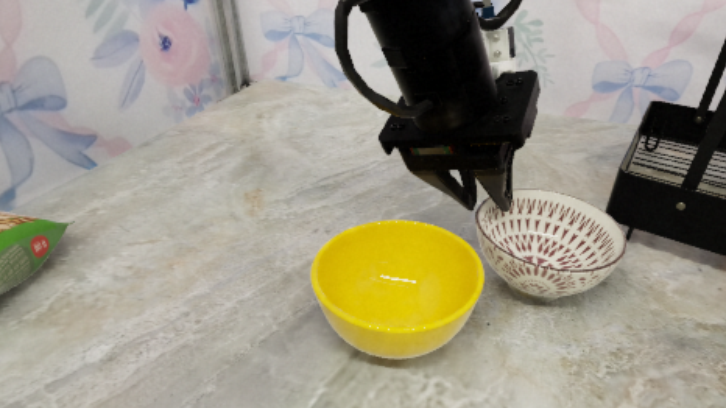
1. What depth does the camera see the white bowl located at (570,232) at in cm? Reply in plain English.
The white bowl located at (570,232) sits 38.4 cm from the camera.
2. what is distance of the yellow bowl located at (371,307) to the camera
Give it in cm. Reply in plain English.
Relative to the camera, the yellow bowl located at (371,307) sits at a depth of 32.4 cm.
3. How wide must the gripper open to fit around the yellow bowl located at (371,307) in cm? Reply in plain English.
Width-wise, the yellow bowl located at (371,307) comes in at 10.3 cm.
